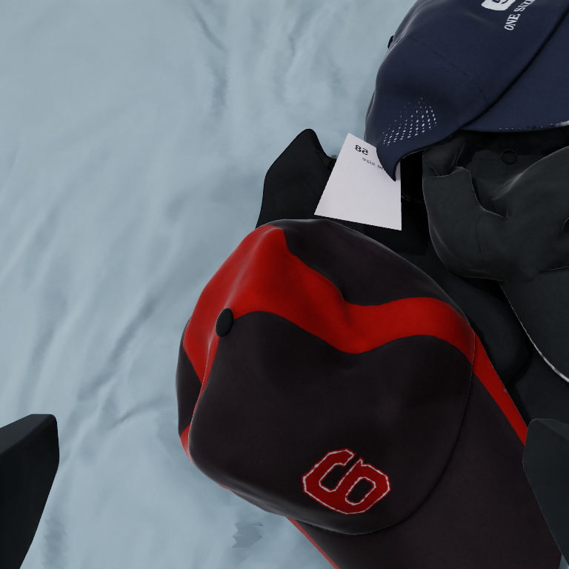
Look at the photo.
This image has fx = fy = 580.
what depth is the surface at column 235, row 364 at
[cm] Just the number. 29.6
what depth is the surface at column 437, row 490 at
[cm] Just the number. 30.2
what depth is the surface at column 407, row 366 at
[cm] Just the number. 29.5
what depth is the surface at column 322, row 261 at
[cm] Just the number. 34.8
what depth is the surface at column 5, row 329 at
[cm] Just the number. 56.1
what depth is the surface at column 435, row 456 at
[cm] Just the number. 30.3
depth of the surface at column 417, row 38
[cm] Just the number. 36.7
